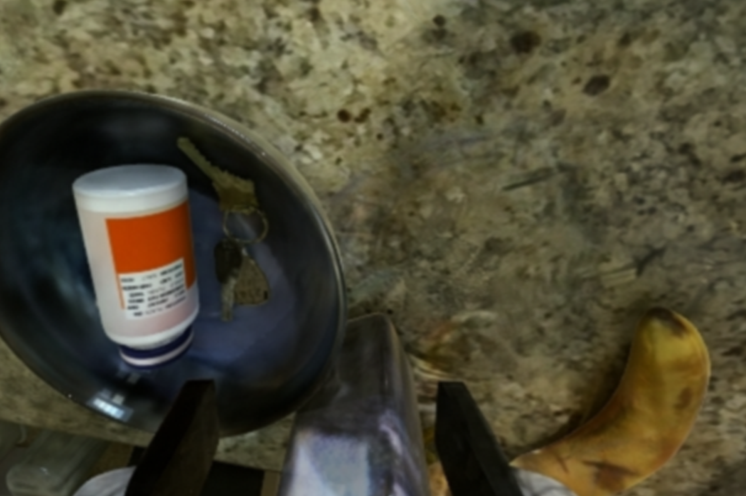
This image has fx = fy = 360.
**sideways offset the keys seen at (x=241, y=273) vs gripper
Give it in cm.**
Left 5.1 cm.

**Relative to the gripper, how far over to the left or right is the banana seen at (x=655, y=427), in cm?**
Right 18.5 cm.

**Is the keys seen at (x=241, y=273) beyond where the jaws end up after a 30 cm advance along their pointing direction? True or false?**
False.

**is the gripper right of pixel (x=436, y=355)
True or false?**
False.

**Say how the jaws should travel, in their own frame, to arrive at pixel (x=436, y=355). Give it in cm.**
Right 7.4 cm, down 6.9 cm, forward 12.2 cm.

